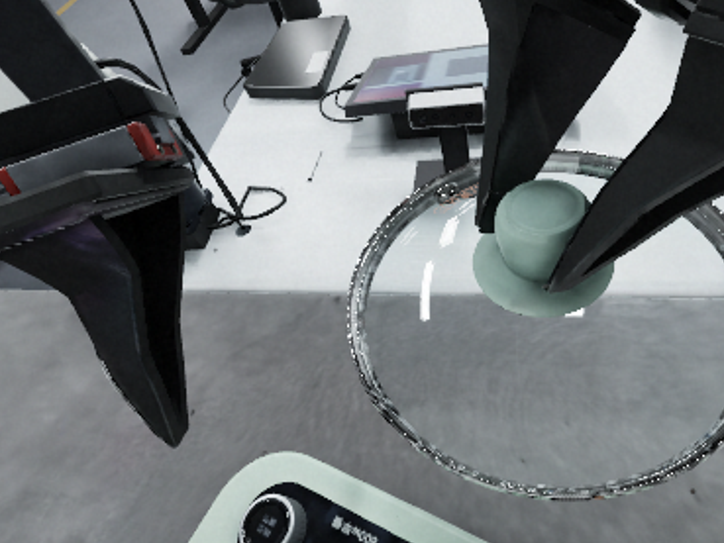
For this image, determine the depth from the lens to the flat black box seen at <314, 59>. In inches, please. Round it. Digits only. 26
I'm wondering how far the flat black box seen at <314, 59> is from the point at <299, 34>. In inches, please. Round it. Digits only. 4
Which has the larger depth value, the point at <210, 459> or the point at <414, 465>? point at <210, 459>
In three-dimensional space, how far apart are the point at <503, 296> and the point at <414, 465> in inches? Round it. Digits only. 8
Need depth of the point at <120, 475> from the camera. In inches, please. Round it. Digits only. 15
